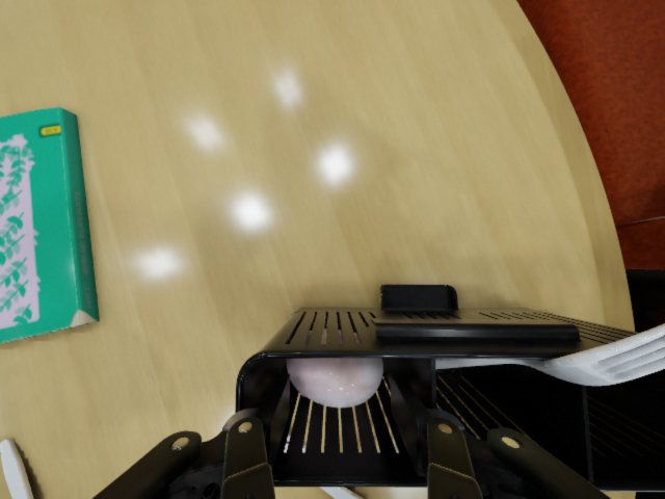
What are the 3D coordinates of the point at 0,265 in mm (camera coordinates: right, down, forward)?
(-323, 16, 197)

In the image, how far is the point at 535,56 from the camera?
23.7cm

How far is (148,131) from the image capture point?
8.91 inches

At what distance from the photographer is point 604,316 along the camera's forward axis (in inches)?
8.27

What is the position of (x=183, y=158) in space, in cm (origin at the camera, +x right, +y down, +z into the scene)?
(-16.5, -10.0, 22.3)

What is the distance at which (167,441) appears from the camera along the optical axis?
6.7cm

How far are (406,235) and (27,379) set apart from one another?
410 mm

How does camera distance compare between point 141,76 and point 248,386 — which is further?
point 141,76

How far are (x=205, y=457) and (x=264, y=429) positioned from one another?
0.019 m

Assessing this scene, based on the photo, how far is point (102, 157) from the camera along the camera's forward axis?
0.223m

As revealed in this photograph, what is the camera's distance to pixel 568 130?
22.9 cm

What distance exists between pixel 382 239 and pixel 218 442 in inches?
7.47

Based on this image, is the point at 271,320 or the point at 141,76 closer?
the point at 271,320

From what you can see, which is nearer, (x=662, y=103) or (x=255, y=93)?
(x=255, y=93)

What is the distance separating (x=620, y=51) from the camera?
0.369m

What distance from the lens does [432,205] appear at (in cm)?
22.0

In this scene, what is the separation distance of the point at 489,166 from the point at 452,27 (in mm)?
176
